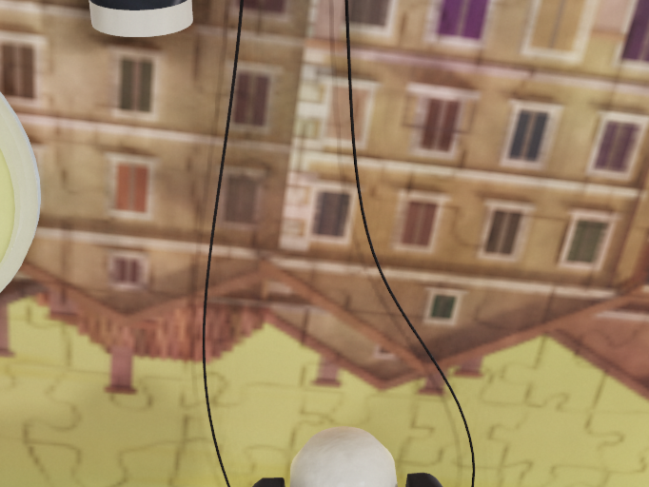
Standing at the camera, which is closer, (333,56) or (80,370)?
(333,56)

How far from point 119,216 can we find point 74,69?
0.022m

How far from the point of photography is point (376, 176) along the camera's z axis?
133 mm

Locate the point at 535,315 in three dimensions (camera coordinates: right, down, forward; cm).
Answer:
(3.2, 1.1, 14.5)

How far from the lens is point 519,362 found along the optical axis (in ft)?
0.492

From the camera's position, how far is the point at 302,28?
0.122 meters

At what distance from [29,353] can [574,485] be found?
9.2 cm

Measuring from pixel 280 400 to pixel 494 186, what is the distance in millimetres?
48

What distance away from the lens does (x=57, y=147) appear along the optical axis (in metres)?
0.130

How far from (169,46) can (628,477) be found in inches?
4.12

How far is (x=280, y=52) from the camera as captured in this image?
0.405 ft

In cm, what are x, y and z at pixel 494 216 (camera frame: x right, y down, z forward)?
(2.4, -0.4, 13.6)

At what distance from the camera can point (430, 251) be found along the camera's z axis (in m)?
0.139

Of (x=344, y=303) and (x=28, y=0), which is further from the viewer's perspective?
(x=344, y=303)

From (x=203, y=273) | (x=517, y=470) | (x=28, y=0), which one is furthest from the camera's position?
(x=517, y=470)

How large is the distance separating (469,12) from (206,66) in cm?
3.4

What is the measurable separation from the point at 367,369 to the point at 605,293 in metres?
0.038

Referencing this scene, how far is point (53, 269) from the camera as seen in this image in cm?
13.9

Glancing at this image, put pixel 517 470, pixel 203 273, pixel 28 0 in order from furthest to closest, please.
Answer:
1. pixel 517 470
2. pixel 203 273
3. pixel 28 0

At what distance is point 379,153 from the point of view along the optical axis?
0.430ft

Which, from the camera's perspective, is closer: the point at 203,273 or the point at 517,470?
the point at 203,273

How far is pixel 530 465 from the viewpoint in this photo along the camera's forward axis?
6.33 inches

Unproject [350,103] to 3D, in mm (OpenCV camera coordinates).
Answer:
(3, -18, 124)
